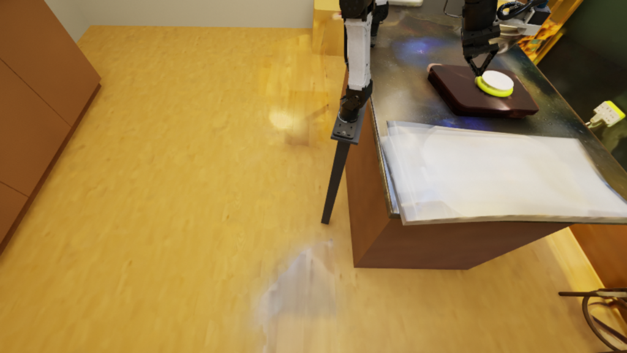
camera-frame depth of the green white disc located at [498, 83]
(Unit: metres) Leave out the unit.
0.930
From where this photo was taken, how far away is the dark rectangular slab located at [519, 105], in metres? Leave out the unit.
0.914
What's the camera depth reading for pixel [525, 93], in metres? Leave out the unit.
0.955
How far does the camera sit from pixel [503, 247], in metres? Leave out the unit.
1.165
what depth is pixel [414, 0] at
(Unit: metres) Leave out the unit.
1.443
